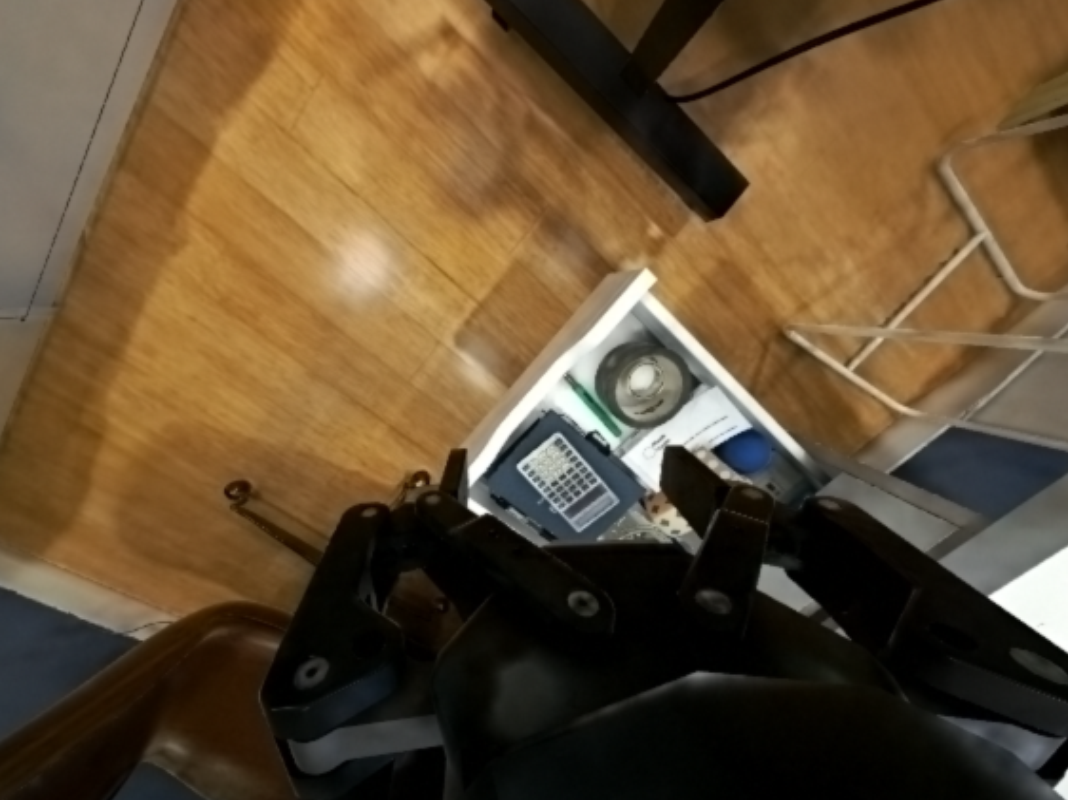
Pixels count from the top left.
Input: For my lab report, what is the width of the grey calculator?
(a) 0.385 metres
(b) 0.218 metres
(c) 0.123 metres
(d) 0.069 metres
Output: d
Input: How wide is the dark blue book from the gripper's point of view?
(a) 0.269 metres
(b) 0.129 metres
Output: b
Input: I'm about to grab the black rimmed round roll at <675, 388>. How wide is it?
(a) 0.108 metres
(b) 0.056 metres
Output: a
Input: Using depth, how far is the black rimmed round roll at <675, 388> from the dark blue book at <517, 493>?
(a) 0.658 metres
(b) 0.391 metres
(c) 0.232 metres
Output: c
